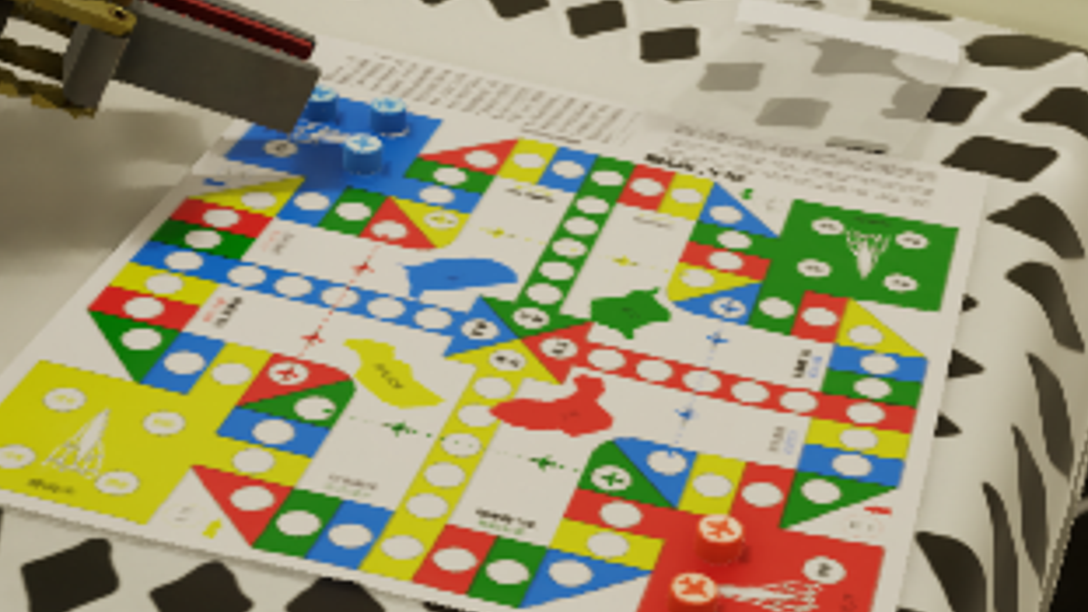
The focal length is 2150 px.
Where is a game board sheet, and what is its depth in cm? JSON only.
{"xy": [334, 319], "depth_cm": 60.1}
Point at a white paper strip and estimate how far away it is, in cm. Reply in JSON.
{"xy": [946, 47], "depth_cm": 79.4}
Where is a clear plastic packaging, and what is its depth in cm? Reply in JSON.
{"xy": [760, 78], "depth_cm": 76.4}
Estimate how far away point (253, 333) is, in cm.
58.9
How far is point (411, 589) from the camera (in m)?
0.504
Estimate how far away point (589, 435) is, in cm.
57.2
